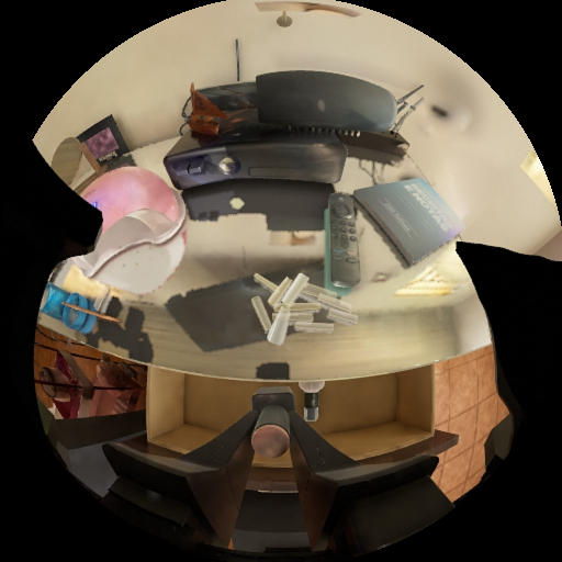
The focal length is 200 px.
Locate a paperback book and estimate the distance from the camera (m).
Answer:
[406,202], 0.270 m

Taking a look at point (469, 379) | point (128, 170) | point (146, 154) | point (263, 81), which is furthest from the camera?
point (469, 379)

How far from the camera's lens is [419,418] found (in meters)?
0.224

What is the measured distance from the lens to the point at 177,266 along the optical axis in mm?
231

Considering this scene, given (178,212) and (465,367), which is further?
(465,367)

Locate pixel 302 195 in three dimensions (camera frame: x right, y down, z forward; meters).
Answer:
(0.033, -0.131, 0.283)

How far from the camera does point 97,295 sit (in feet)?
0.691

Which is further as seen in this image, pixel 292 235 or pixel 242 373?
pixel 292 235

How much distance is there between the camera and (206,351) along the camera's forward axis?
0.188 metres

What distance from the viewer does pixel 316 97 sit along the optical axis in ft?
0.567

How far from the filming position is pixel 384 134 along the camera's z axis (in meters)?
0.346

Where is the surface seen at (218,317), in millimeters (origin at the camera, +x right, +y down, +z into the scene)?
(-67, 40, 204)

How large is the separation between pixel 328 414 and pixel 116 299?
40.9cm

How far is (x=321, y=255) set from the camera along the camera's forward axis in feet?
0.778

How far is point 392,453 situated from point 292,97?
50.9 cm

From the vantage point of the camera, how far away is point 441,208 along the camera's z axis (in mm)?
274

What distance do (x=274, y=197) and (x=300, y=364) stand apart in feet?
0.770

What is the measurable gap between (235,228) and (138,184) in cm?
15.2
